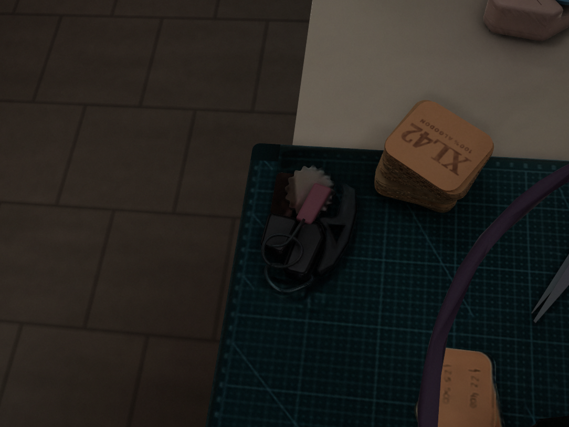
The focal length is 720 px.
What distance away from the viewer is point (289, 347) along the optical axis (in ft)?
1.627

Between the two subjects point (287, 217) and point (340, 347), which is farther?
point (287, 217)

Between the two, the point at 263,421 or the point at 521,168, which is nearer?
the point at 263,421

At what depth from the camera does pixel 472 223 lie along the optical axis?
1.711 ft

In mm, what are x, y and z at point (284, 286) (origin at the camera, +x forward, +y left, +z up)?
(516, 0, -52)

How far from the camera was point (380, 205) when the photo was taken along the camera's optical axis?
0.536 metres

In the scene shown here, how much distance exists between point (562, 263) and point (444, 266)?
8.1 cm

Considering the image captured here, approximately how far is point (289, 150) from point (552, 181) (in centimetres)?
32.0

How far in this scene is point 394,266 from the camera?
51.4 cm

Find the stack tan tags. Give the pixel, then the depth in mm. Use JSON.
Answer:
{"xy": [430, 148], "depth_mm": 488}

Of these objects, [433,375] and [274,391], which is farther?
[274,391]

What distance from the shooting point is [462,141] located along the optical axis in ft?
1.601

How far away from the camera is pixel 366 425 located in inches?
18.42

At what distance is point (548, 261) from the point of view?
50.3 cm

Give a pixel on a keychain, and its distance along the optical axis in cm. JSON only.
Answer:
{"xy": [304, 189], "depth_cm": 53.7}

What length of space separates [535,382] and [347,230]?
16.1 centimetres

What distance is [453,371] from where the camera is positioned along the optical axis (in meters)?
0.473

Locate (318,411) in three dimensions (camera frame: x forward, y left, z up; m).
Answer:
(0.475, -0.022, -0.131)

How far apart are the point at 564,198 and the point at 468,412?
17.4 cm
